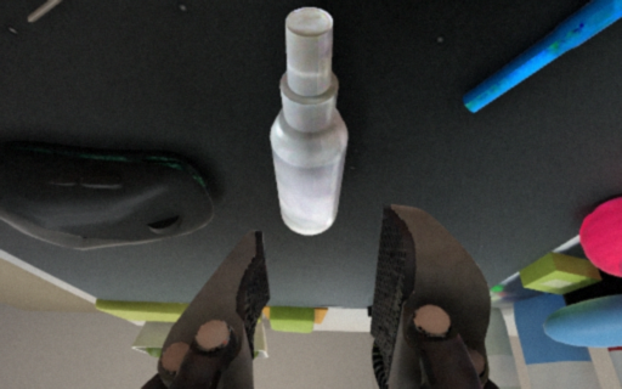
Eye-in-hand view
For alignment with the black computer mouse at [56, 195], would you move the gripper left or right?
left
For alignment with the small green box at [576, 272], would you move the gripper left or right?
right
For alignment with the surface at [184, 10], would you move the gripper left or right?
left
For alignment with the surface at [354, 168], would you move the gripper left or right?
right
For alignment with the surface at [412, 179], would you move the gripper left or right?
right
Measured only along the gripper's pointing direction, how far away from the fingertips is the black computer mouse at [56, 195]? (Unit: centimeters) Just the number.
2.9
